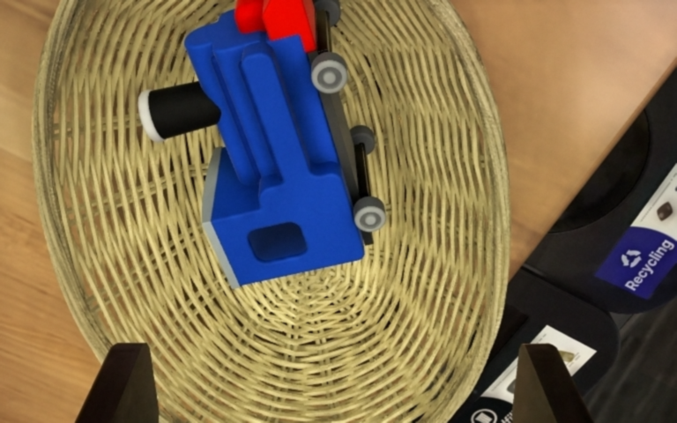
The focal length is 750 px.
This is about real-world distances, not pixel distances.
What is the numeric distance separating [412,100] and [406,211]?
0.050 m

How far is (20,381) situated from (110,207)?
137 millimetres

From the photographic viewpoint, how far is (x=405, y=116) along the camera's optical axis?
0.292 metres

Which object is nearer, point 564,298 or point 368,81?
point 368,81

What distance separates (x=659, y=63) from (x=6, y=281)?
0.296 meters

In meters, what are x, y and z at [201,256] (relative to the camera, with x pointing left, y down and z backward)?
(0.060, 0.019, -0.328)

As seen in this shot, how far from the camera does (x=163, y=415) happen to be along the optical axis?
0.304 m

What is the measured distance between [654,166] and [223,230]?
66.9 centimetres

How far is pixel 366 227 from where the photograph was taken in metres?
0.260

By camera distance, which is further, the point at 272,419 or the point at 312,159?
the point at 272,419

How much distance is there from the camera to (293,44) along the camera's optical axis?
230mm

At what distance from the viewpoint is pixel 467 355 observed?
0.991 ft

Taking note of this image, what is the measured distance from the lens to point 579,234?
84.6 centimetres

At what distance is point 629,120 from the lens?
30.9 centimetres

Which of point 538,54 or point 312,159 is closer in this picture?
point 312,159

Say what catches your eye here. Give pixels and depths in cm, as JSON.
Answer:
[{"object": "pale yellow basket", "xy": [420, 54], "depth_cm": 26.5}]

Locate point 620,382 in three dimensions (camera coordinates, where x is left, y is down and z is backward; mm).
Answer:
(-601, 364, -1608)

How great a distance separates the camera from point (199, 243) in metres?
0.324
